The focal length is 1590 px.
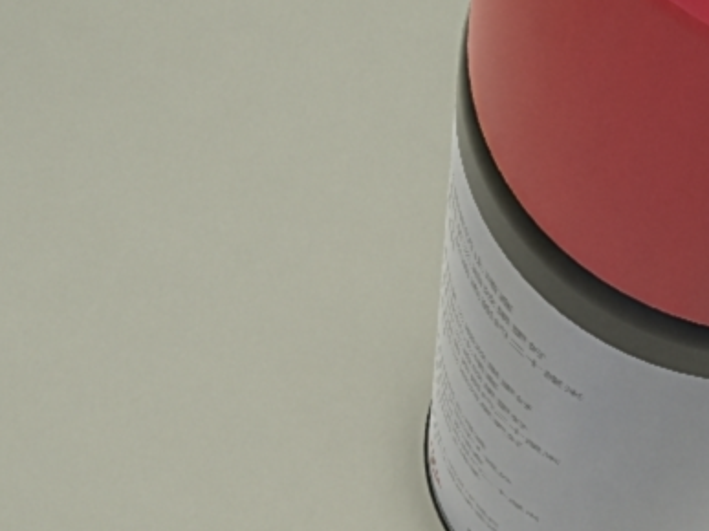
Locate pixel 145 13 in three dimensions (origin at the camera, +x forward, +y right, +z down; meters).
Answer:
(0.345, -0.043, -0.052)

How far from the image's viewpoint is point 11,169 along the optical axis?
0.331 m

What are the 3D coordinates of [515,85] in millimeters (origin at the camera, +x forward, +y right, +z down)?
(147, 15, -16)

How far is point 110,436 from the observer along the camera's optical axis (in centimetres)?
30.9

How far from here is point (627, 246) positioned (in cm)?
14.9

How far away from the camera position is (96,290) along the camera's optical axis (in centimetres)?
32.1

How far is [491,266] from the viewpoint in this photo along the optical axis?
18.0 cm

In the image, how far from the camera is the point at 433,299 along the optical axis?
1.046 feet

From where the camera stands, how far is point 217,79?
1.112 feet

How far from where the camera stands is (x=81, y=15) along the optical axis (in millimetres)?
345

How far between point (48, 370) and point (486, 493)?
0.102 m

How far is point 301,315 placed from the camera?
1.043 ft

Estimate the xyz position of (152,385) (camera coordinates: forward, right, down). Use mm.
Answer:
(313, -38, 23)
